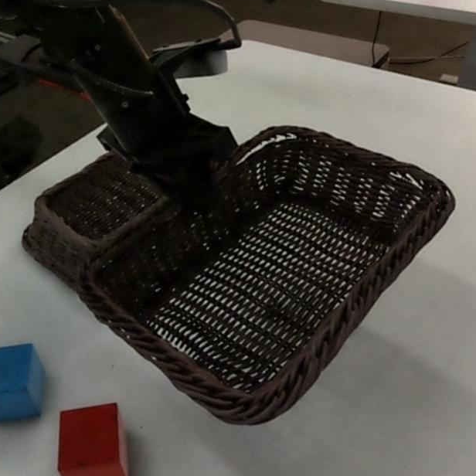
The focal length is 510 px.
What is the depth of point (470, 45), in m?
1.238
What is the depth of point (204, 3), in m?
0.342
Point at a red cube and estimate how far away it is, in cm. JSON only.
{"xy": [93, 464], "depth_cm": 39.9}
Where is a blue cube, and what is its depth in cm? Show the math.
Location: (5, 378)
Edge pixels: (3, 347), (13, 420)
Size in pixels = √((13 - 3)² + (420 - 347)²) = 74 px
Real size ≈ 6.8 cm
Depth = focal length × real size / size in pixels = 510 × 6.8 / 74 = 46.9 cm
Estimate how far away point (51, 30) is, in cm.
36.0
